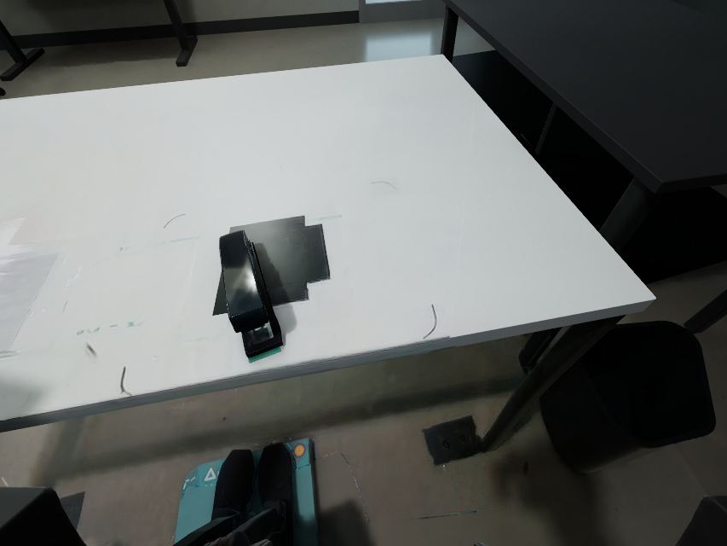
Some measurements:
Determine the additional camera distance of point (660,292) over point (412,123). The extra depth of point (660,292) over point (412,123) is 0.62 m.
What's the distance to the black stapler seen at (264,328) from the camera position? The black stapler seen at (264,328) is at a depth of 0.39 m.
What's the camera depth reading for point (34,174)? Relative to the camera, point (34,174) sits at a depth of 0.62 m.
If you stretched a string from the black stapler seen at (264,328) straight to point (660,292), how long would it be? Measured in 3D, the distance from the black stapler seen at (264,328) to point (660,292) is 1.52 m.
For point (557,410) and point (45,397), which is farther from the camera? Out of point (557,410) and point (45,397), the one further from the camera is point (557,410).
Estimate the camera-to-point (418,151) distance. The distance from the camera to point (418,151) is 0.62 m.
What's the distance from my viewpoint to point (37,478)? Along the camera's viewing axis, point (37,478) is 0.99 m out.
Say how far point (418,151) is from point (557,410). Measured in 3D, the distance from point (418,151) to point (557,410) is 0.79 m.
